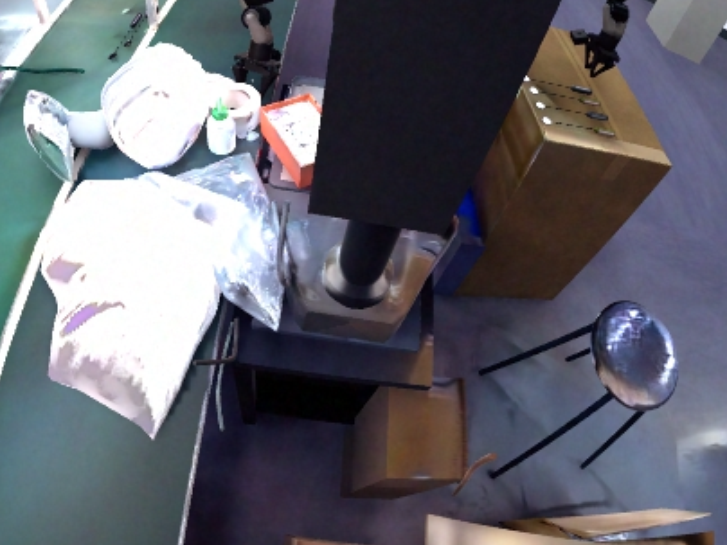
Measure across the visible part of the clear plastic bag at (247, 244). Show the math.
Real size ≈ 13.0 cm
Edges: (212, 258), (274, 234)
Size in pixels = √((274 − 212)² + (258 − 234)²) = 66 px
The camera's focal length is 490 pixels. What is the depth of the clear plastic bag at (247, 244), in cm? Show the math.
Distance = focal length × real size / size in pixels = 490 × 13.0 / 66 = 96.5 cm
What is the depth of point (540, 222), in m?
1.361
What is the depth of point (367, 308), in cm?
85.5
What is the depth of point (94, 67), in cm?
122.0
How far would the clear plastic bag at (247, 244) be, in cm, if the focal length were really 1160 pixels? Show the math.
Distance = focal length × real size / size in pixels = 1160 × 13.0 / 66 = 228.5 cm
